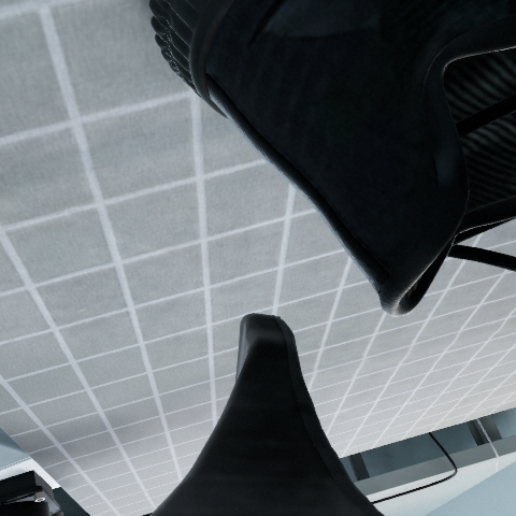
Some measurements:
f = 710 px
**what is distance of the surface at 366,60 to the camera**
13.3 centimetres

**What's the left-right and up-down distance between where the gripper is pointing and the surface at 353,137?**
left by 0.5 centimetres; up by 3.1 centimetres

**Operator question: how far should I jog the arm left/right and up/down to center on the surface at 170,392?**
left by 3.6 centimetres; down by 21.7 centimetres

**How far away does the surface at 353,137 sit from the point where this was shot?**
13.4 centimetres

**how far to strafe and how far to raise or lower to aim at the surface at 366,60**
left by 0.3 centimetres; up by 4.5 centimetres

